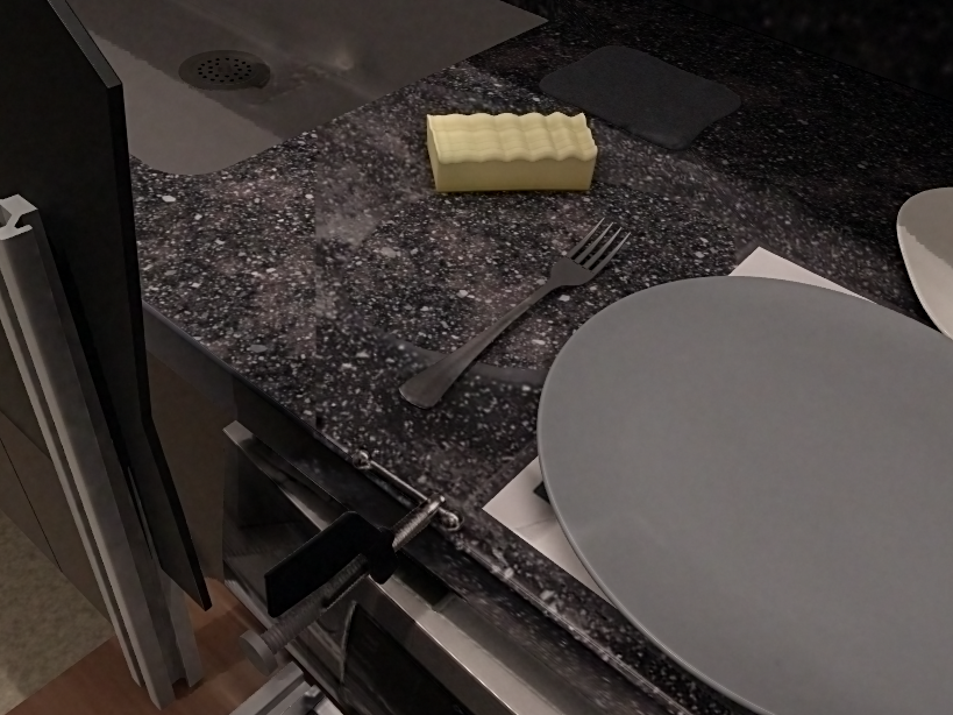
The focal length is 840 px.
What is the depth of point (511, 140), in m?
0.549
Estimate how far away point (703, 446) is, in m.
0.400
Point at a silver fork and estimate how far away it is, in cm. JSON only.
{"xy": [438, 384], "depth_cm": 42.0}
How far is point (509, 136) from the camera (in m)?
0.552
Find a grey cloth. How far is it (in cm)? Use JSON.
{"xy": [614, 78], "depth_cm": 68.8}
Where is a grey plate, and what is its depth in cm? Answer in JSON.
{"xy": [879, 459], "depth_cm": 40.4}
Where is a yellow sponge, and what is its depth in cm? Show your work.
Position in the image: (539, 167)
Edge pixels: (428, 153), (597, 150)
Apparent span = √((597 − 428)² + (153 − 150)²) = 169 px
Actual span ≈ 11.1 cm
Distance from the camera = focal length × actual span / apparent span = 840 × 11.1 / 169 = 55.2 cm
